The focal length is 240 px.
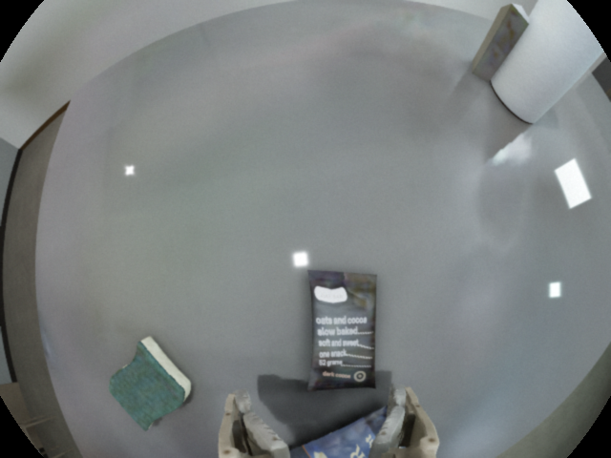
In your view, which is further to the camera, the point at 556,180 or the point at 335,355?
the point at 556,180

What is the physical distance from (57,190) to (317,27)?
22.61 inches

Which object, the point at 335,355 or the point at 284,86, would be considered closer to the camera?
the point at 335,355

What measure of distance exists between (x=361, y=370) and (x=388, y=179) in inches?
7.84

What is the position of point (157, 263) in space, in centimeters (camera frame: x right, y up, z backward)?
(-17.1, -4.0, -23.8)

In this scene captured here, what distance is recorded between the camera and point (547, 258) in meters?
0.217

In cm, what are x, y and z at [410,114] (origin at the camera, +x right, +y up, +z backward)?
(13.7, 15.0, -27.0)

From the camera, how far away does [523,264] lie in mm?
219

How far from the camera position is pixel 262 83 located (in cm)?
29.1

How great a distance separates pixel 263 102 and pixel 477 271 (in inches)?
13.26

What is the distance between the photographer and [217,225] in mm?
245

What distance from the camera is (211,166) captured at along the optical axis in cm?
26.2

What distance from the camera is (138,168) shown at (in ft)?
0.884

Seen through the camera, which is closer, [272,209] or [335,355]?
[335,355]

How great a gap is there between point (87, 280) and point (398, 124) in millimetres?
476

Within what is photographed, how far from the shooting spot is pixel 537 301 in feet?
0.675

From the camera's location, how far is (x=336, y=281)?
0.219m
